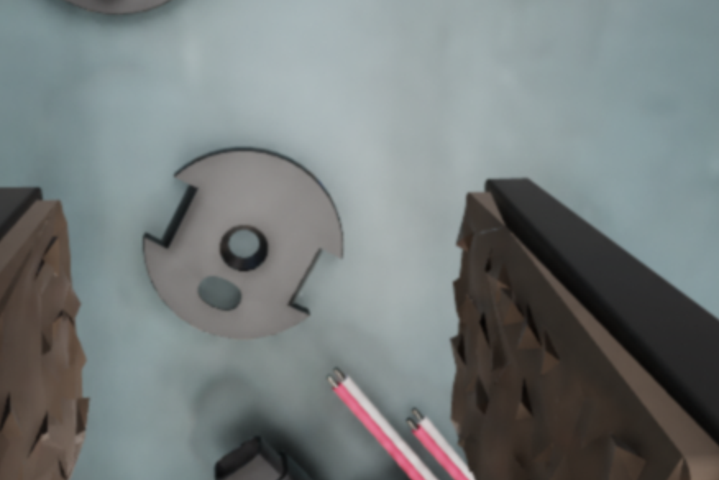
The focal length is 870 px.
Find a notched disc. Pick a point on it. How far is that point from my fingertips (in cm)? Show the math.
Where the fingertips would meet: pixel (268, 317), depth ≈ 8.3 cm
Notched disc: pixel (297, 244), depth ≈ 10.6 cm
Forward = object depth − fingertip depth = 10.6 − 8.3 = 2.3 cm
Right of the fingertips ≈ 0.3 cm
Down from the fingertips ≈ -0.7 cm
Distance = √(forward² + right² + down²) = √(2.3² + 0.3² + (-0.7)²) = 2.4 cm
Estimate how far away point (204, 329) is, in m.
0.109
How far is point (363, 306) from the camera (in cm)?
11.2
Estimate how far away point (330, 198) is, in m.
0.105
